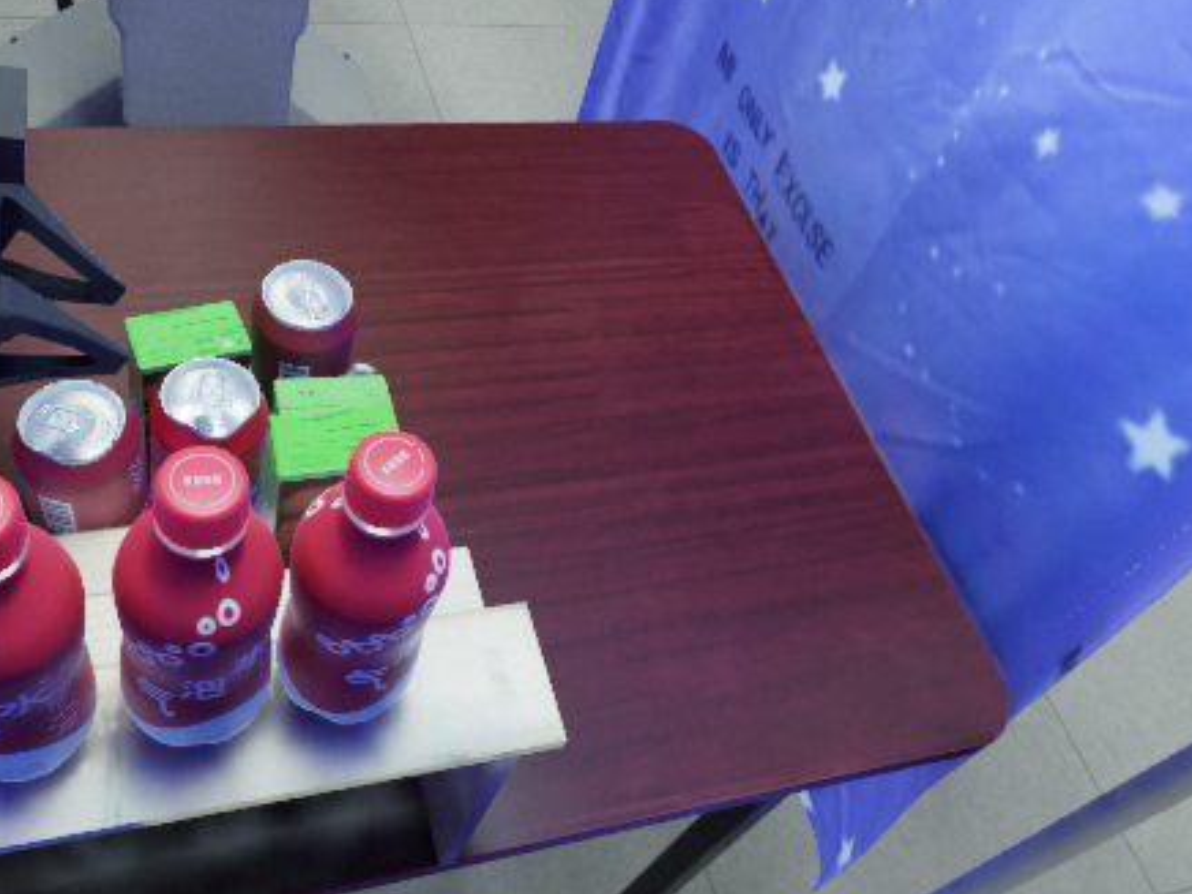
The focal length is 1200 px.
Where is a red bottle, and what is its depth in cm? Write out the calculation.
Pixel: (173, 635)
Edges: (120, 627), (273, 627)
Apparent size = 273 - 120 = 153 px
True size ≈ 5.1 cm
Distance from the camera = focal length · true size / apparent size = 1200 · 5.1 / 153 = 40.0 cm
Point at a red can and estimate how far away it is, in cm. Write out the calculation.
Pixel: (97, 490)
Edges: (65, 380), (90, 529)
Apparent size = √((90 - 65)² + (529 - 380)²) = 151 px
True size ≈ 8.3 cm
Distance from the camera = focal length · true size / apparent size = 1200 · 8.3 / 151 = 66.0 cm
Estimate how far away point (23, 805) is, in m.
0.462
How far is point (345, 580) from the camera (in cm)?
41.6
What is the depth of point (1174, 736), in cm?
172.7
